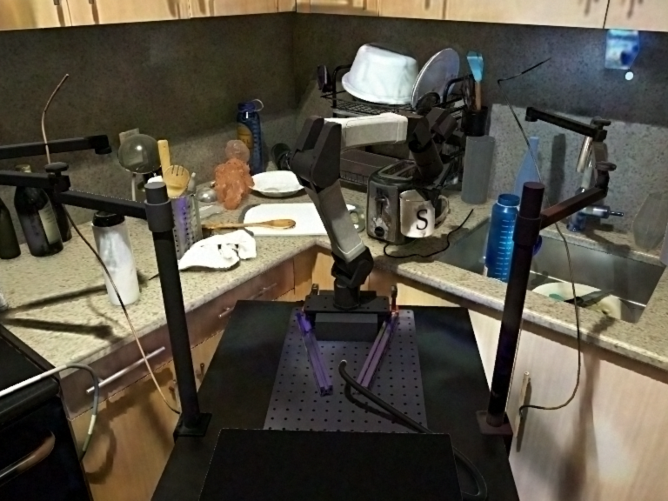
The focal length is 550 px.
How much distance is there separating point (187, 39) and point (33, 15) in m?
0.681

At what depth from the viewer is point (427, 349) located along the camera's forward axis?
1.247 m

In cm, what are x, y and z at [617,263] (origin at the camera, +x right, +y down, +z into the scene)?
(82.8, 3.9, 158.6)

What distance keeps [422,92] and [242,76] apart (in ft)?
2.377

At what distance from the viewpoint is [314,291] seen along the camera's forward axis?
4.579ft

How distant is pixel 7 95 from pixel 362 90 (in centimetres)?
99.5

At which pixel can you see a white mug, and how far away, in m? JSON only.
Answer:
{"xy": [413, 219], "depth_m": 1.372}

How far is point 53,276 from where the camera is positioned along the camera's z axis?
142.2 centimetres

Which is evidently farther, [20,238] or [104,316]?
[20,238]

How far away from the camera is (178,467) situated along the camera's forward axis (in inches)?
37.51

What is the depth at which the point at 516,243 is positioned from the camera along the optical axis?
86.4 centimetres

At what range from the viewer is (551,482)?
4.678 ft

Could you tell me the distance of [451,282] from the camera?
1384mm

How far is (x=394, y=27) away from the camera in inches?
75.06

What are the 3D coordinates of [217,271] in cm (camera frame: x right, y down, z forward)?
(-30.5, 5.6, 143.9)

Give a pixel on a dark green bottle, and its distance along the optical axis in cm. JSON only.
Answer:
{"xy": [8, 243], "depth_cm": 148.5}

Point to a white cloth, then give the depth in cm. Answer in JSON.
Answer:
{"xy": [205, 260], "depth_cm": 141.6}

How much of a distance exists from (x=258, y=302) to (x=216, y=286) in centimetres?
12.3

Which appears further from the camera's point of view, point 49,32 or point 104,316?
point 49,32

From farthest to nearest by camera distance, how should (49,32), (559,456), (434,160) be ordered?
1. (49,32)
2. (559,456)
3. (434,160)
